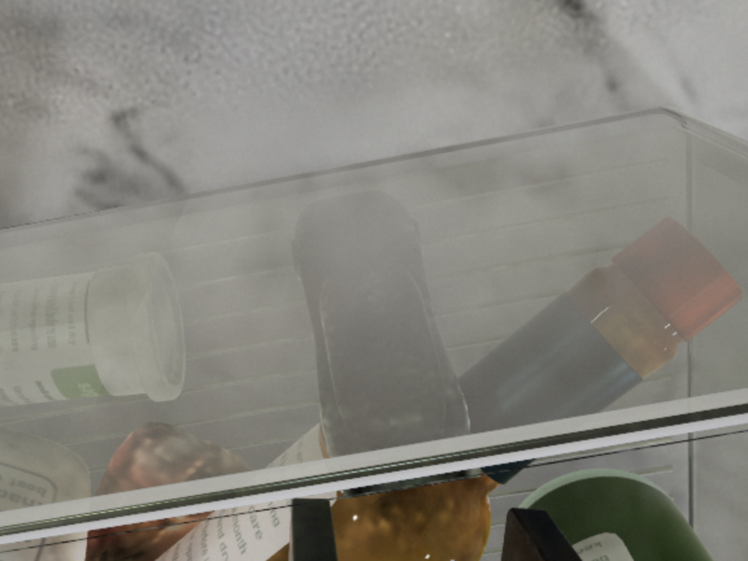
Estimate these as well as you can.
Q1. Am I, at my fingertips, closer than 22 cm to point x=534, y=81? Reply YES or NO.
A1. YES

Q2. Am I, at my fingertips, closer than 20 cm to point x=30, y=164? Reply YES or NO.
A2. YES

